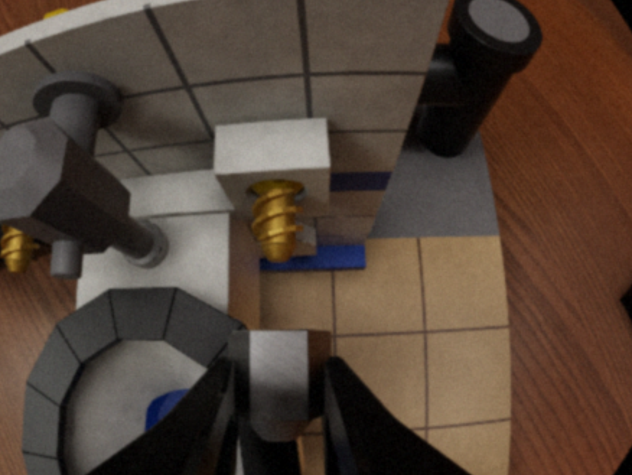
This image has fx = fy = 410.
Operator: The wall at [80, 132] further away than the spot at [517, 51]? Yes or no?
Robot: no
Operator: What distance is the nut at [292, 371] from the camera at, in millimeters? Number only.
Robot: 84
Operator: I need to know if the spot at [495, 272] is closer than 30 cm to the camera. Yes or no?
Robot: yes
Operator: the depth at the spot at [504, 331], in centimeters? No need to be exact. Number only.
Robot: 22
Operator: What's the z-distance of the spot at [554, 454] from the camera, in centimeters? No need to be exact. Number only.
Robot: 23
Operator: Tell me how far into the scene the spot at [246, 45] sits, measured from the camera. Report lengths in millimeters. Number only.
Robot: 73
